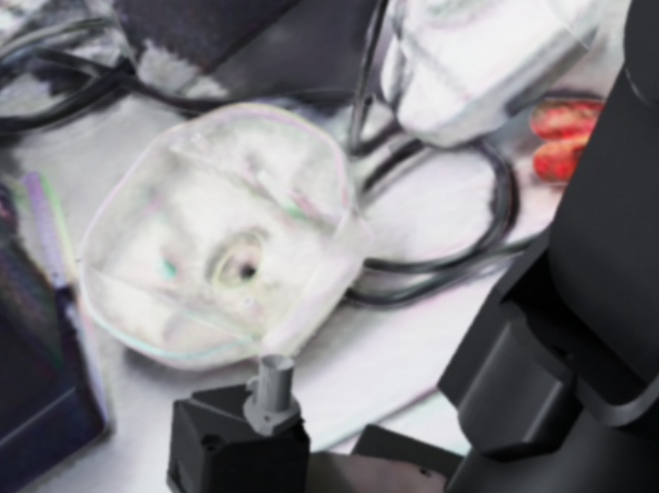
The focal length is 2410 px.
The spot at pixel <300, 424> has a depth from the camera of 536 millimetres.
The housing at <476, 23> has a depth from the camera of 932 millimetres.
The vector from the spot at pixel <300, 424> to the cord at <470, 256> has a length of 341 millimetres.
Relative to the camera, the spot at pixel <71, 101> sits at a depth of 1046 millimetres.
